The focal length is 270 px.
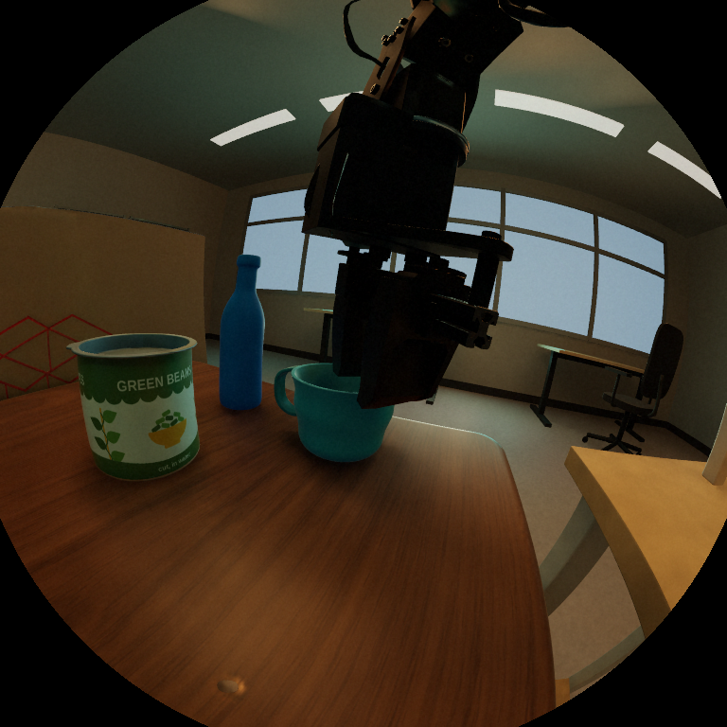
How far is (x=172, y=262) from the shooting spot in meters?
0.258

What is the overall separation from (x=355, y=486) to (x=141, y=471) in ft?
0.317

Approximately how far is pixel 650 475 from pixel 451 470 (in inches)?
7.33

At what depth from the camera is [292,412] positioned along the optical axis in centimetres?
15.1

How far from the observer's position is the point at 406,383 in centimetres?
9.7

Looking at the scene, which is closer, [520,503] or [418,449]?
[520,503]

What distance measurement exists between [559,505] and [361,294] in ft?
5.045

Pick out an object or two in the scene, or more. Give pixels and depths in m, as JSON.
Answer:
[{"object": "blue bottle", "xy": [249, 319], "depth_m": 0.165}]

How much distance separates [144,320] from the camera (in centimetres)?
23.0

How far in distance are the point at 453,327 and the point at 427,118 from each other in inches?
2.91

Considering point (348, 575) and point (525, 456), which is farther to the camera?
point (525, 456)

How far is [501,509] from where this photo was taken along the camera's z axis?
10.1 centimetres

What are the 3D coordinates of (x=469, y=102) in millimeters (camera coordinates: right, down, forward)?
(48, -118, 76)

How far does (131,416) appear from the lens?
77 millimetres

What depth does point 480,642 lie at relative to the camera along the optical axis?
4.0cm

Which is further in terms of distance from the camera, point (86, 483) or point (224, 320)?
point (224, 320)

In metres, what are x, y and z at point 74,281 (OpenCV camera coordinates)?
(-0.270, -0.077, 0.142)

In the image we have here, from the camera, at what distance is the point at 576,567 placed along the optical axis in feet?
0.459
